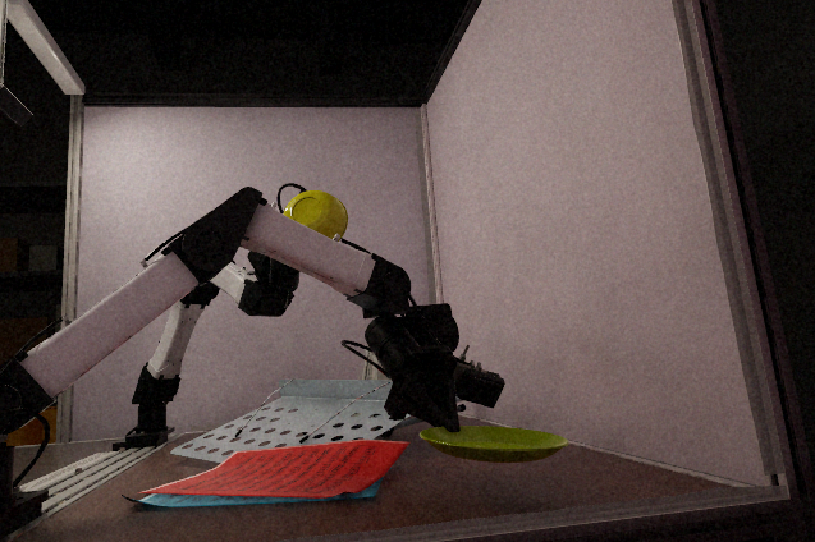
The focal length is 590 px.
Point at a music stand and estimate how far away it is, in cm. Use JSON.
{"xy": [316, 404], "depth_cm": 110.7}
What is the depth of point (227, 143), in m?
1.737
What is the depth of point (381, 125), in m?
1.823
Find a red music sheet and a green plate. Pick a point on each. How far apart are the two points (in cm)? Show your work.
Red music sheet: pixel (284, 465), depth ≈ 82.2 cm
Green plate: pixel (535, 444), depth ≈ 65.4 cm
Offset in the image plane ≈ 31.8 cm
Depth offset = 82.2 - 65.4 = 16.8 cm
Straight-line distance = √(offset in the image plane² + depth offset²) = √(31.8² + 16.8²) = 36.0 cm
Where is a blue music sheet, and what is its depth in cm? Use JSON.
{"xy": [154, 497], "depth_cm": 72.4}
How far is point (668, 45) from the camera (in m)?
0.694
